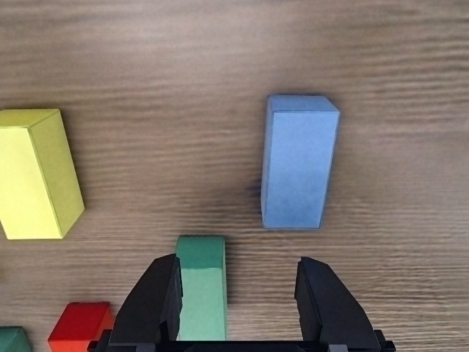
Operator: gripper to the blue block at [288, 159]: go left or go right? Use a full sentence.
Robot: The blue block at [288, 159] is positioned to the gripper's right.
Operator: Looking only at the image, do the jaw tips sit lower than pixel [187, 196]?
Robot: Yes.
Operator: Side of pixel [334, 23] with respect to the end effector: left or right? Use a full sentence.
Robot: Relative to the end effector, pixel [334, 23] falls on the right.
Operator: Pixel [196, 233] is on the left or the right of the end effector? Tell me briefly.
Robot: To center on pixel [196, 233], the arm must translate left.
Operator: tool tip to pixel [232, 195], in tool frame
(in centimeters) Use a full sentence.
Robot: For the jaws to reach pixel [232, 195], they need to travel 0.3 cm to the left, 0.9 cm up and 5.3 cm forward.
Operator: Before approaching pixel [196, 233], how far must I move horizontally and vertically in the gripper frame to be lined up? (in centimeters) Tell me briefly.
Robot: Go 2.6 cm to the left and 1.8 cm down.
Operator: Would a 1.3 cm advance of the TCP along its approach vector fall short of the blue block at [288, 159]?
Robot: yes
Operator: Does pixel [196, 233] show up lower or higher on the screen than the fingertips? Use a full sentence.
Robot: In the photo, pixel [196, 233] appears higher than the fingertips.
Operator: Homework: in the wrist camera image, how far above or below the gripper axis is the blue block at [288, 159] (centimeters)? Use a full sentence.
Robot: In the wrist camera image, the vertical offset of the blue block at [288, 159] from the gripper's pointing line is 4.4 cm up.
